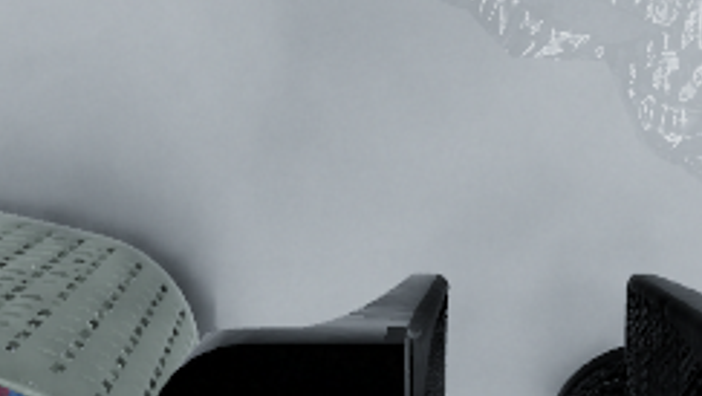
Query: How far is point (157,276) from me, looking through this camera?
A) 27.7 centimeters B) 57.3 centimeters C) 39.8 centimeters D) 19.3 centimeters
Result: A) 27.7 centimeters
Query: Ranking point (238,354) and point (1,186) by distance from the camera, which comes out farther?
A) point (238,354) B) point (1,186)
Result: B) point (1,186)
Query: Estimate the distance that separates point (148,241) and point (238,354).
A) 23.3 centimeters B) 12.2 centimeters
Result: A) 23.3 centimeters
Query: I need to know which of point (70,296) and point (677,362) is farther from the camera.
A) point (70,296) B) point (677,362)
Result: A) point (70,296)
Query: the depth at point (486,195)?
A) 26.6 centimeters B) 14.1 centimeters
Result: A) 26.6 centimeters
Query: From where this photo was taken, how far away is point (148,241)?
A) 60.1 centimeters B) 29.7 centimeters
Result: B) 29.7 centimeters
